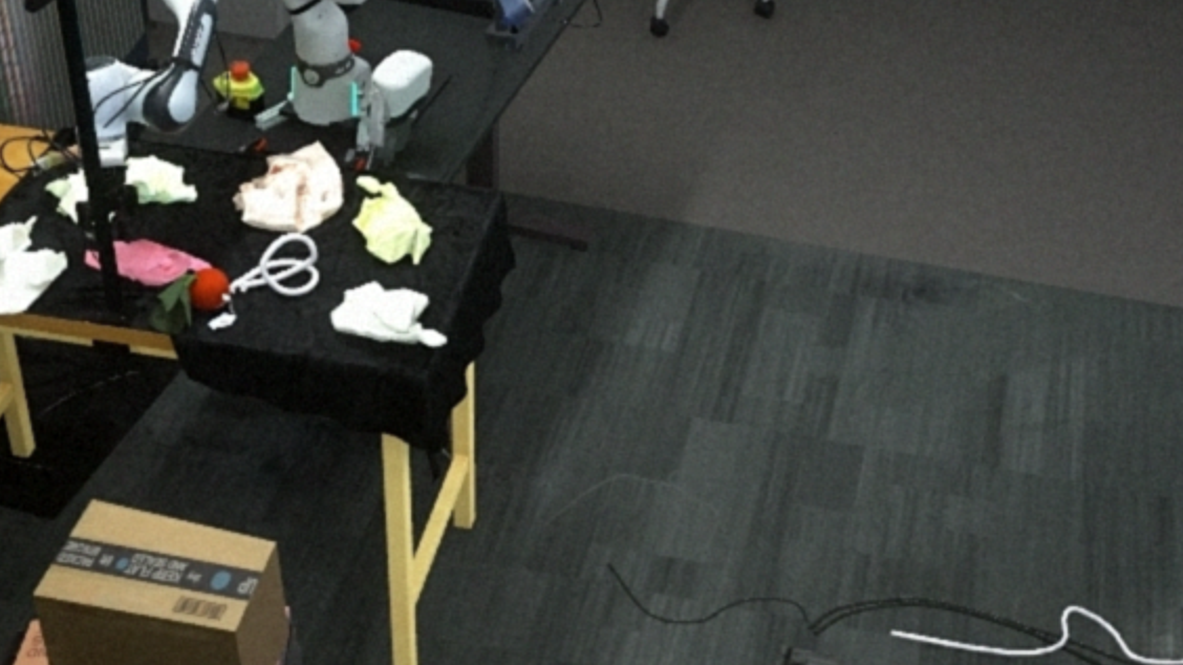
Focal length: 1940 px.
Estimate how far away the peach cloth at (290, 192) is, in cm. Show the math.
True size ≈ 20.5 cm
Edges: (241, 209), (339, 177)
Size in the image = √((339 - 241)² + (209 - 177)²) = 103 px
Depth = focal length · true size / size in the image = 1940 · 20.5 / 103 = 386.1 cm
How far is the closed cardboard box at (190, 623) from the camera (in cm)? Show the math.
True size ≈ 43.3 cm
Edges: (35, 587), (285, 645)
Size in the image = √((285 - 35)² + (645 - 587)²) = 257 px
Depth = focal length · true size / size in the image = 1940 · 43.3 / 257 = 326.9 cm
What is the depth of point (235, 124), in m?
4.240
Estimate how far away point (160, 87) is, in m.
3.486
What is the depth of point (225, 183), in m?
3.910
